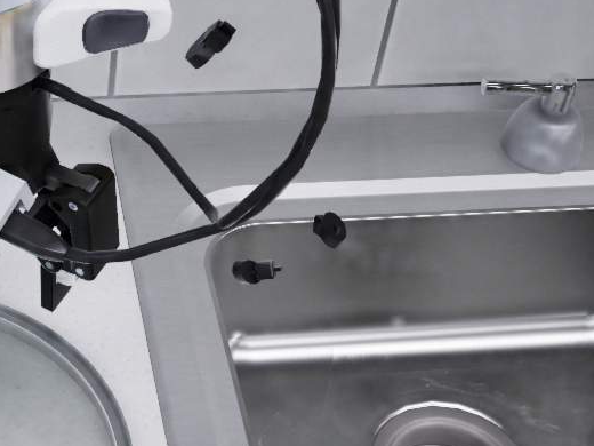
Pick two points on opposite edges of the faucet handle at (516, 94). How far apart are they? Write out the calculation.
Physical size ≈ 6.3 cm
Edges: (483, 94), (574, 94)
Apparent size = 574 - 483 = 91 px
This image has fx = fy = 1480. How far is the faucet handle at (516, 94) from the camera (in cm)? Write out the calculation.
Depth = focal length · physical size / apparent size = 1480 · 6.3 / 91 = 102.5 cm
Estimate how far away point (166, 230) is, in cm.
100.0
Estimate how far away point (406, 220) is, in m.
1.036
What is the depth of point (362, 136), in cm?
107.9
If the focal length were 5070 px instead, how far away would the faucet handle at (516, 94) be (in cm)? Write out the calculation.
Depth = focal length · physical size / apparent size = 5070 · 6.3 / 91 = 351.0 cm
